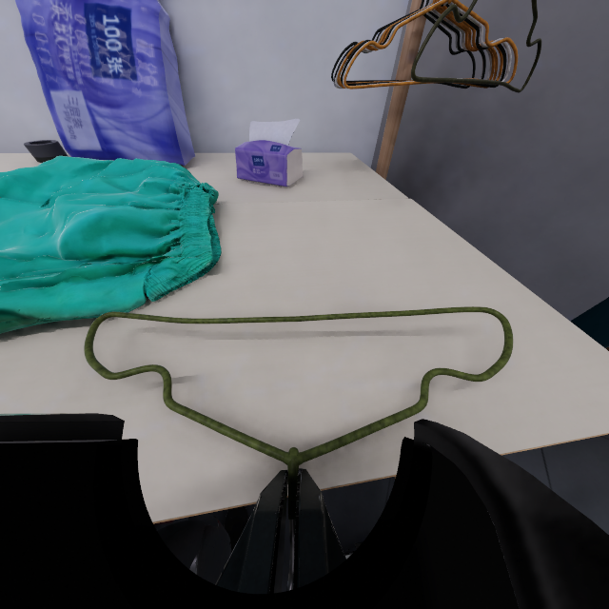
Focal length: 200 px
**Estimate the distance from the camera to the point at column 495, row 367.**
120mm

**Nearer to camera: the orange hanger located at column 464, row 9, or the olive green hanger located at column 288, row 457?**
The olive green hanger

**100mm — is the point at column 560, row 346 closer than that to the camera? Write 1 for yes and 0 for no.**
0

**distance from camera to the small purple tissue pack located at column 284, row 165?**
397mm

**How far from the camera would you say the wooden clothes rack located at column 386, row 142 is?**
504mm

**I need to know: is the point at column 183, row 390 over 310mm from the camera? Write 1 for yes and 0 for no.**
0

